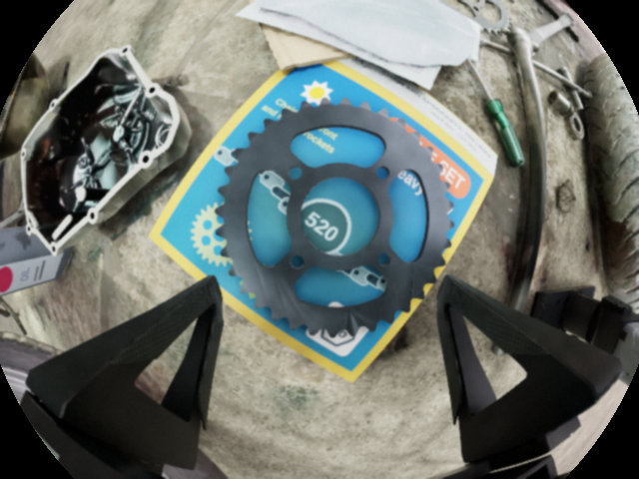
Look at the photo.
<question>How far away from the viewer does the engine cover located at x=91, y=135 sit?</question>
<answer>0.189 metres</answer>
<question>I'd like the distance from the camera to the green handled screwdriver located at x=513, y=151.</question>
<answer>0.193 metres</answer>
<question>From where the camera stands, is the black sprocket located at x=397, y=150 or pixel x=484, y=111 closer?</question>
<answer>the black sprocket located at x=397, y=150</answer>
<question>Need depth of pixel x=508, y=199 from the camera.</question>
<answer>0.218 metres</answer>
<question>From where the camera stands, is pixel x=69, y=259 or pixel x=264, y=118 closer?</question>
<answer>pixel x=264, y=118</answer>
